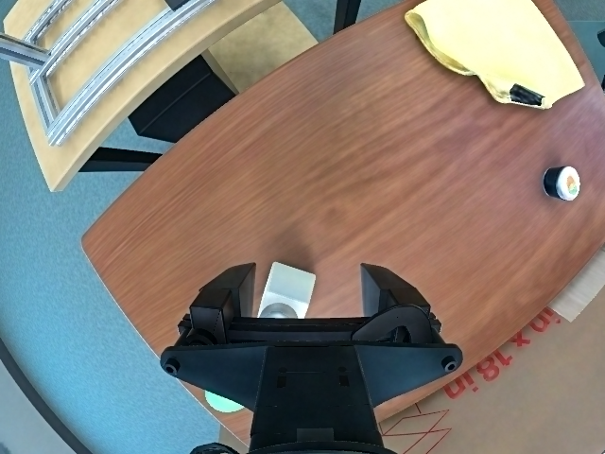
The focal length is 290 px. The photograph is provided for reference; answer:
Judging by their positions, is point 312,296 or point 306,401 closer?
point 306,401

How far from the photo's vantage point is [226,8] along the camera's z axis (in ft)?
0.73

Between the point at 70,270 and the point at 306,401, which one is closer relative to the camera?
the point at 306,401

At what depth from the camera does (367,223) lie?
9.00 inches

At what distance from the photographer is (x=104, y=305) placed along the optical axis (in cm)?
102.6

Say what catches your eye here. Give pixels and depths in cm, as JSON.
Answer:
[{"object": "sushi roll", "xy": [564, 176], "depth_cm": 18.4}, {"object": "white shaker", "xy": [294, 295], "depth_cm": 18.8}, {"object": "yellow folded cloth", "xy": [485, 46], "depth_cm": 18.2}]

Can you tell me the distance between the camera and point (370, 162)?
22.1cm

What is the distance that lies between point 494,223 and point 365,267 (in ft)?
0.56

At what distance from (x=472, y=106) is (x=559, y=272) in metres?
0.20

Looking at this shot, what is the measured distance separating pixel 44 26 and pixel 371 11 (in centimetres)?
94.7

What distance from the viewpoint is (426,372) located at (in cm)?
8.2

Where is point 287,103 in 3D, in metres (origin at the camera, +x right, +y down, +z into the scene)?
(-0.011, -0.097, 0.216)

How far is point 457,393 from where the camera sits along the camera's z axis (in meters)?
0.24

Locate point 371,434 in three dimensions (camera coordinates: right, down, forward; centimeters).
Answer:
(1.4, 4.1, 4.7)

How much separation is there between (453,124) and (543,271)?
181mm

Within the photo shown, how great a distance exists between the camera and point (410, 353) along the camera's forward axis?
0.08m

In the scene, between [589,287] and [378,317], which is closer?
[378,317]

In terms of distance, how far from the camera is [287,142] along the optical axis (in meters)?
0.22
